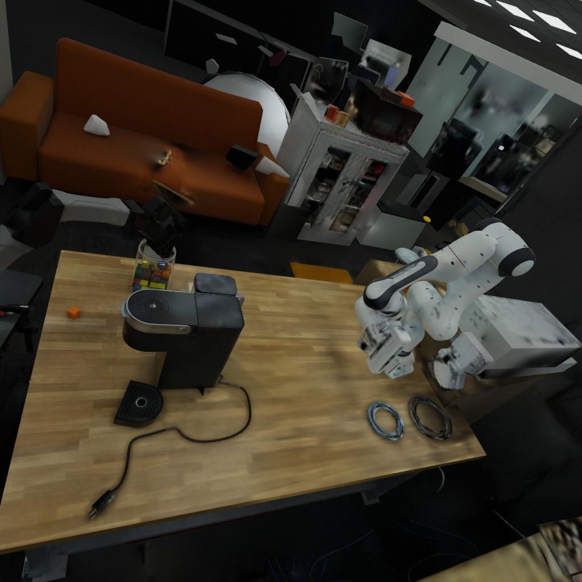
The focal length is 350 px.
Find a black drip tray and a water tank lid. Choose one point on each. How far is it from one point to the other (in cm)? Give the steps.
Black drip tray: pixel (132, 407), depth ≈ 96.0 cm
Water tank lid: pixel (208, 281), depth ≈ 101.4 cm
Offset in the image plane ≈ 39.5 cm
Depth offset = 101.4 − 96.0 = 5.4 cm
Total distance = √(offset in the image plane² + depth offset²) = √(39.5² + 5.4²) = 39.9 cm
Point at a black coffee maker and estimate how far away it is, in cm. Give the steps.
Location: (182, 357)
Edge pixels: (122, 337), (234, 346)
Apparent span = √((234 − 122)² + (346 − 337)²) = 112 px
Actual span ≈ 28.3 cm
Distance from the camera = focal length × actual span / apparent span = 350 × 28.3 / 112 = 88.4 cm
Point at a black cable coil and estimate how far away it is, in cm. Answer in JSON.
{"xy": [423, 398], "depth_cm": 145.8}
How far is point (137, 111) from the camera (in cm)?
264.7
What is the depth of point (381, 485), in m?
1.772
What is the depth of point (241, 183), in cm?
280.0
